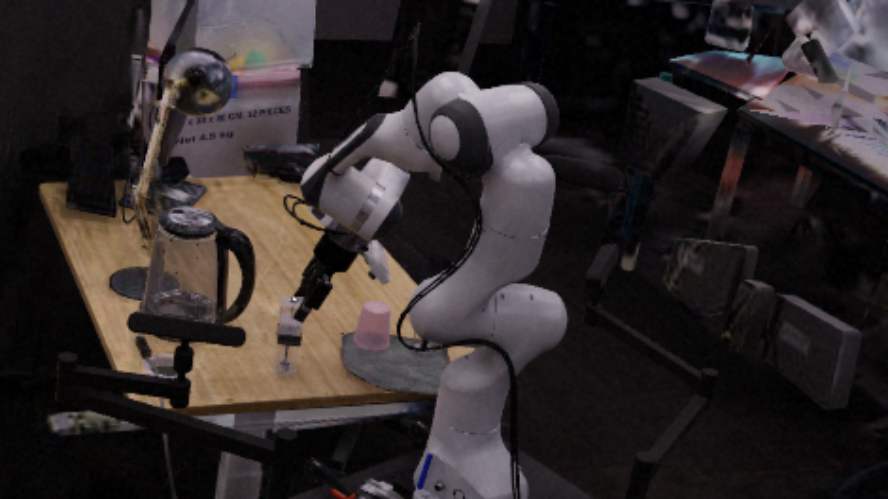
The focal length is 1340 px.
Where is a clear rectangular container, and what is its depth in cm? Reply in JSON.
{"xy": [286, 360], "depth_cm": 256.8}
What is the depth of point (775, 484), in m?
3.848
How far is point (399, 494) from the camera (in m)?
2.290
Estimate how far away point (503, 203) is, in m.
1.997
